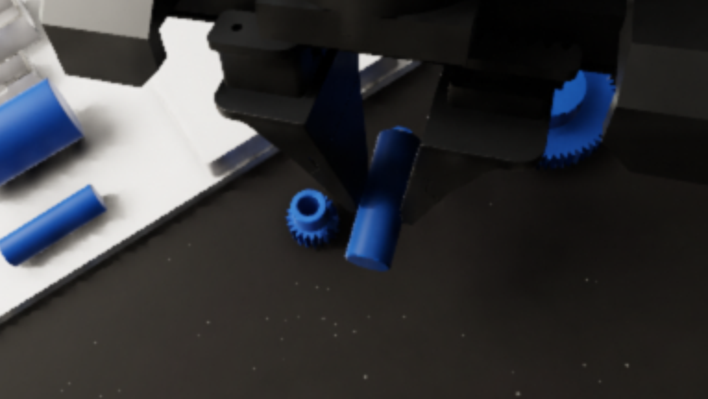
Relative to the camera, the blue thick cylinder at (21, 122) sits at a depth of 11.1 inches.
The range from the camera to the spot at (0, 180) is 11.5 inches.
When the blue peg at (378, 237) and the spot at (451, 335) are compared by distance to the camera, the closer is the blue peg at (378, 237).
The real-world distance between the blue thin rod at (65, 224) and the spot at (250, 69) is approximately 6.1 inches.
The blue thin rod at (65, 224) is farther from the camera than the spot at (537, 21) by 4.7 inches.
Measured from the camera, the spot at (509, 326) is 10.5 inches away.
